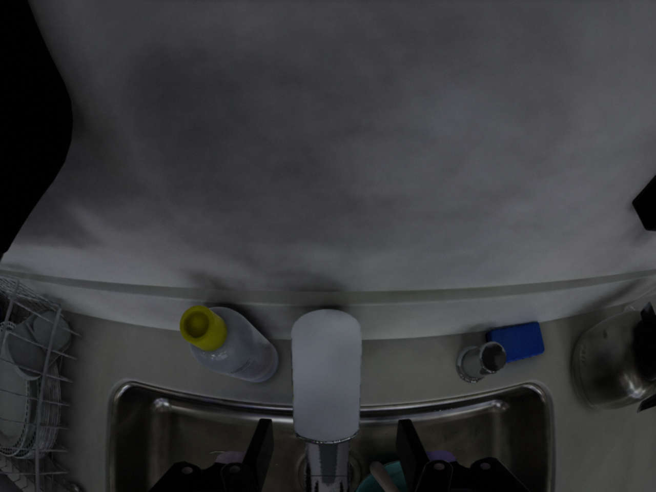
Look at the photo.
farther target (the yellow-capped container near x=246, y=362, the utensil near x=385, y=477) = utensil
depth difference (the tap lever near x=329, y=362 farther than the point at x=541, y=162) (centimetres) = 7
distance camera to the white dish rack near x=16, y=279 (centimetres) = 22
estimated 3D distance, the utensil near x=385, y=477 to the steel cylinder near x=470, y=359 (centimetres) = 23
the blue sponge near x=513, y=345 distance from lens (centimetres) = 34
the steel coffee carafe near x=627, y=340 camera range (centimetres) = 23
